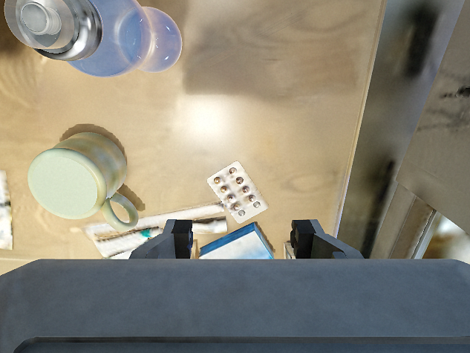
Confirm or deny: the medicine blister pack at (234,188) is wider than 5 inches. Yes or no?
no

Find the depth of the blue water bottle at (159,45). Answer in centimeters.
28 centimeters

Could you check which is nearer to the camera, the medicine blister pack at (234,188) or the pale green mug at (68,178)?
the pale green mug

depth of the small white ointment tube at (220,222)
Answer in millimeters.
456 millimeters

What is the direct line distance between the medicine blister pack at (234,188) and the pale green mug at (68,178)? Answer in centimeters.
23 centimeters

